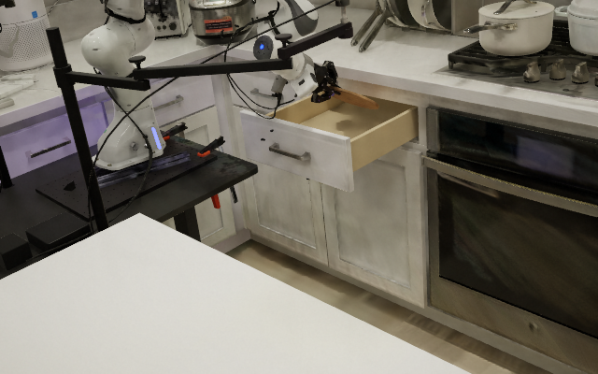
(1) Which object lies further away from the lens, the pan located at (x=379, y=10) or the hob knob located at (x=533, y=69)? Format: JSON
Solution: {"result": "pan"}
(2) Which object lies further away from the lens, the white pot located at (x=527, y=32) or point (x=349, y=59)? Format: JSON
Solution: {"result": "point (x=349, y=59)"}
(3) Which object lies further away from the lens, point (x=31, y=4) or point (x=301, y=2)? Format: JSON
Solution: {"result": "point (x=31, y=4)"}
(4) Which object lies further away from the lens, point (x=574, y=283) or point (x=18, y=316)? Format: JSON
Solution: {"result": "point (x=574, y=283)"}
